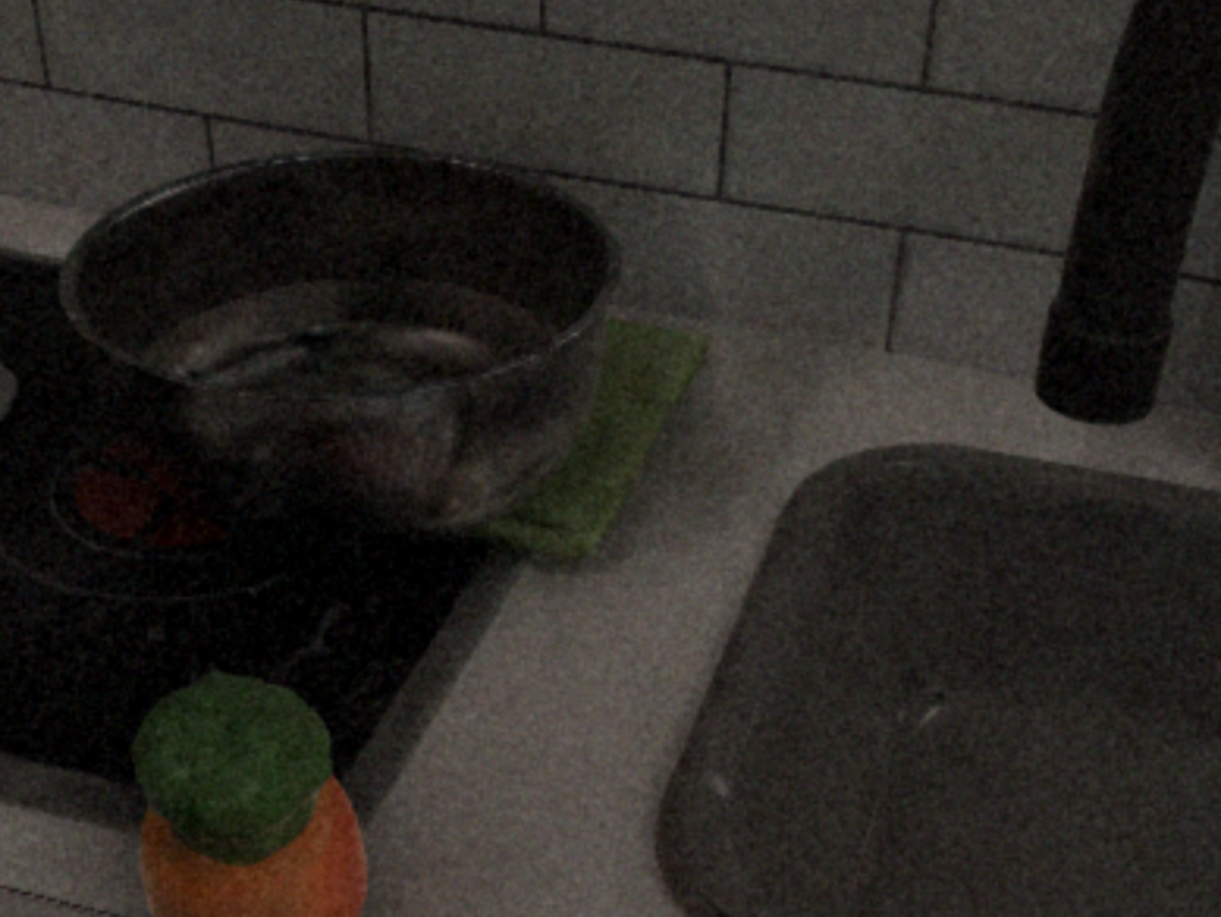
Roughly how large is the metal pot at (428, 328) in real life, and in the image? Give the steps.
Actual size ~ 10.4 cm
Edges: (87, 350), (601, 350)
Size in pixels = 601 - 87 = 514 px
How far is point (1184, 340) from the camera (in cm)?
47.2
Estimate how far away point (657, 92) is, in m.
0.470
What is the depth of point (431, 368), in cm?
45.2
